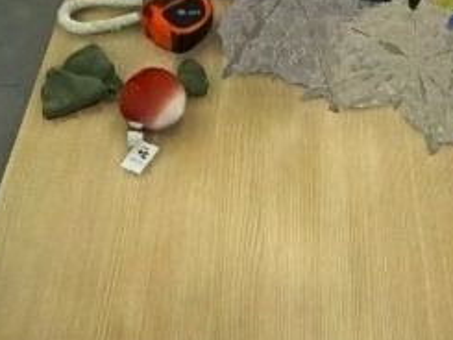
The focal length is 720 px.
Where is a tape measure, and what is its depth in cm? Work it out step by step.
Position in the image: (169, 15)
Edges: (146, 37), (210, 5)
Span in the image = √((210 − 146)² + (37 − 5)²) = 72 px
True span ≈ 10.0 cm
Distance from the camera = focal length × true span / span in the image = 720 × 10.0 / 72 = 100.0 cm
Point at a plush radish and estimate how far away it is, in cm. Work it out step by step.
Position in the image: (154, 98)
Edges: (44, 78), (202, 96)
Span in the image = √((202 − 44)² + (96 − 78)²) = 159 px
True span ≈ 20.2 cm
Distance from the camera = focal length × true span / span in the image = 720 × 20.2 / 159 = 91.5 cm
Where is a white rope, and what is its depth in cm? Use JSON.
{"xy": [108, 2], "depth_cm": 103.0}
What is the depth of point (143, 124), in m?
0.87
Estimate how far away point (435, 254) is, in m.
0.82
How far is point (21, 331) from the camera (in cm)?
71.3
